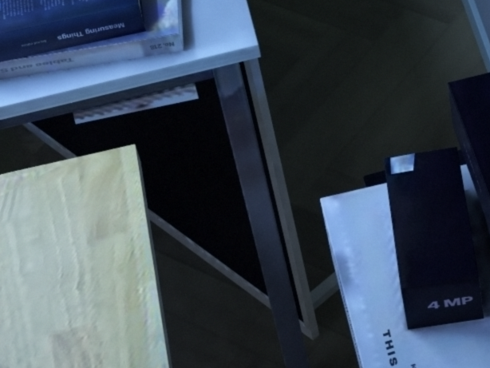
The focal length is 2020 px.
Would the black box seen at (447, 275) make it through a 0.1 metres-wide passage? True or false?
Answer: True.
